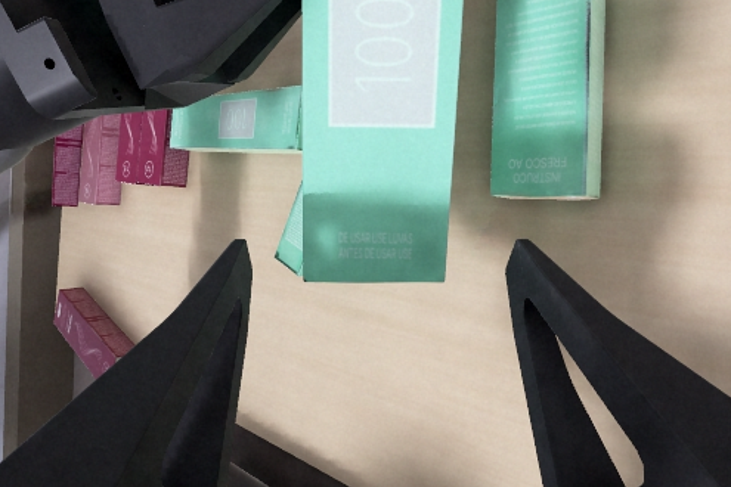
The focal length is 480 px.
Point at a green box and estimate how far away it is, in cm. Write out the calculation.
Position in the image: (553, 47)
Endpoints: (496, 24), (603, 27)
Size in pixels = √((603 - 496)² + (27 - 24)²) = 107 px
Physical size ≈ 5.3 cm
Depth = focal length × physical size / size in pixels = 480 × 5.3 / 107 = 23.8 cm
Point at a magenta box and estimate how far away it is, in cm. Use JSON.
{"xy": [129, 164], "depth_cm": 51.2}
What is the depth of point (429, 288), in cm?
31.2
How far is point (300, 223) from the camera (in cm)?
32.2
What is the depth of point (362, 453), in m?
0.340
